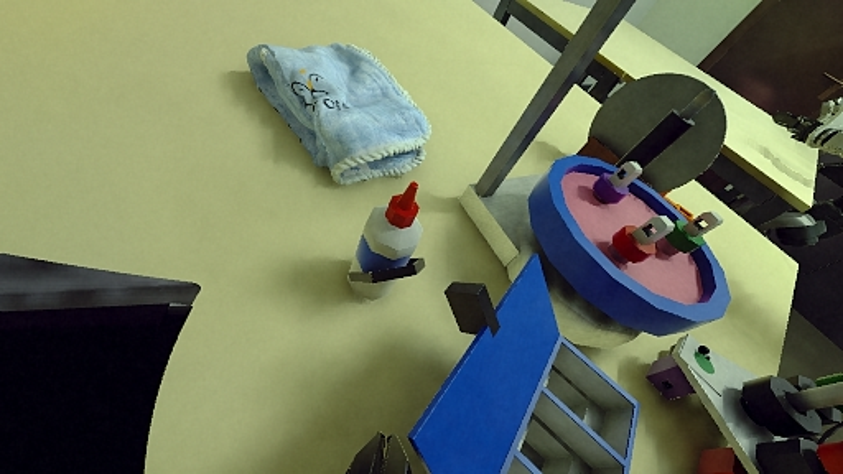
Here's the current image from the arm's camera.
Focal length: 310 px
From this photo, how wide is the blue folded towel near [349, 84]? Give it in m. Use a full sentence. The span of the blue folded towel near [349, 84] from edge to edge is 0.112 metres.
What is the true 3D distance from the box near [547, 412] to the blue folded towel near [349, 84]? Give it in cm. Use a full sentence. The segment joining the box near [547, 412] and the blue folded towel near [349, 84] has a length of 31.0 centimetres.
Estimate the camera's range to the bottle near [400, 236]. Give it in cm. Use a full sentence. The distance between the lens and the bottle near [400, 236] is 17.1 centimetres.
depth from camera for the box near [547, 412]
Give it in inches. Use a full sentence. The distance from the camera to the box near [547, 412] is 6.8 inches.
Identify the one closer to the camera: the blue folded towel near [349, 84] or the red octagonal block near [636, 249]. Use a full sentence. Of the blue folded towel near [349, 84] and the red octagonal block near [636, 249], the camera is closer to the red octagonal block.
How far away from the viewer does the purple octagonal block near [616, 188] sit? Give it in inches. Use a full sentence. From the lens, the purple octagonal block near [616, 188] is about 10.1 inches away.
